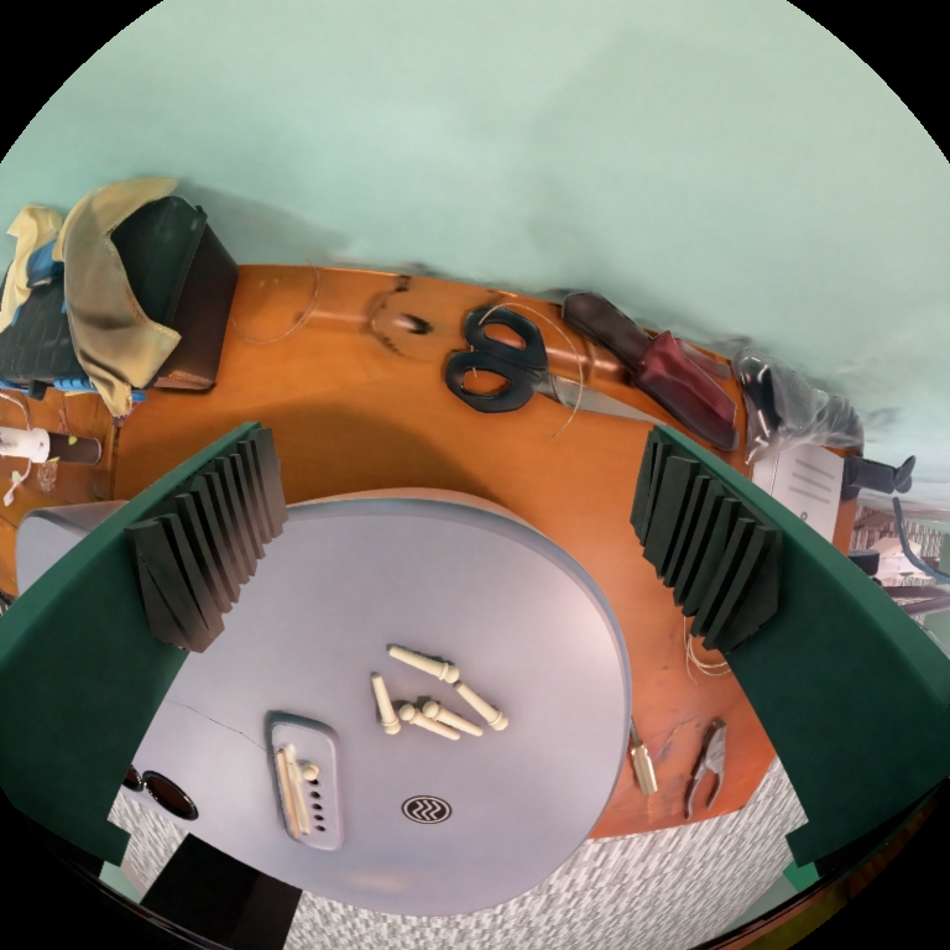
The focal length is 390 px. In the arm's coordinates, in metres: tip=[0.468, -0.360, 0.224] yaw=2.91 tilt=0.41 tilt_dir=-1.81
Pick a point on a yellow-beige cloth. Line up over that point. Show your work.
Yellow-beige cloth: pixel (106, 356)
Where the gripper would land: (458, 469)
Offset right in the picture: about -0.167 m
Offset up in the picture: about 0.054 m
Picture right, in the arm's axes = (cos(yaw), sin(yaw)) = (cos(2.91), sin(2.91)) = (-0.973, 0.230)
Picture up, in the arm's axes = (-sin(yaw), cos(yaw)) = (-0.230, -0.973)
Move = offset right * picture right + offset up * picture up = -0.167 * (-0.973, 0.230) + 0.054 * (-0.230, -0.973) = (0.150, -0.091) m
Target = tip + move = (0.468, -0.360) + (0.150, -0.091) = (0.618, -0.451) m
Length of the move = sqrt(0.150^2 + (-0.091)^2) = 0.175 m
Lined up before moving (within 0.02 m)? 0.175 >= 0.02, so no
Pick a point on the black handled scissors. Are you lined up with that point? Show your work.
Black handled scissors: pixel (491, 360)
Where the gripper would land: (458, 469)
Offset right in the picture: about 0.019 m
Offset up in the picture: about 0.066 m
Picture right, in the arm's axes = (cos(yaw), sin(yaw)) = (cos(2.91), sin(2.91)) = (-0.973, 0.230)
Picture up, in the arm's axes = (-sin(yaw), cos(yaw)) = (-0.230, -0.973)
Move = offset right * picture right + offset up * picture up = 0.019 * (-0.973, 0.230) + 0.066 * (-0.230, -0.973) = (-0.034, -0.060) m
Target = tip + move = (0.468, -0.360) + (-0.034, -0.060) = (0.434, -0.420) m
Length of the move = sqrt((-0.034)^2 + (-0.060)^2) = 0.069 m
Lined up (within 0.02 m)? 0.069 >= 0.02, so no
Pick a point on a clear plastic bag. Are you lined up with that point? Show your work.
Clear plastic bag: pixel (779, 389)
Where the gripper would land: (458, 469)
Offset right in the picture: about 0.227 m
Offset up in the picture: about 0.060 m
Picture right, in the arm's axes = (cos(yaw), sin(yaw)) = (cos(2.91), sin(2.91)) = (-0.973, 0.230)
Picture up, in the arm's axes = (-sin(yaw), cos(yaw)) = (-0.230, -0.973)
Move = offset right * picture right + offset up * picture up = 0.227 * (-0.973, 0.230) + 0.060 * (-0.230, -0.973) = (-0.235, -0.006) m
Target = tip + move = (0.468, -0.360) + (-0.235, -0.006) = (0.233, -0.366) m
Length of the move = sqrt((-0.235)^2 + (-0.006)^2) = 0.235 m
Lined up (within 0.02 m)? 0.235 >= 0.02, so no
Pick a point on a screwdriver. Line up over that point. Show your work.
Screwdriver: pixel (640, 762)
Where the gripper would land: (458, 469)
Offset right in the picture: about 0.143 m
Offset up in the picture: about -0.233 m
Picture right, in the arm's axes = (cos(yaw), sin(yaw)) = (cos(2.91), sin(2.91)) = (-0.973, 0.230)
Picture up, in the arm's axes = (-sin(yaw), cos(yaw)) = (-0.230, -0.973)
Move = offset right * picture right + offset up * picture up = 0.143 * (-0.973, 0.230) + (-0.233) * (-0.230, -0.973) = (-0.086, 0.260) m
Target = tip + move = (0.468, -0.360) + (-0.086, 0.260) = (0.382, -0.100) m
Length of the move = sqrt((-0.086)^2 + 0.260^2) = 0.274 m
Lined up before moving (within 0.02 m)? 0.274 >= 0.02, so no
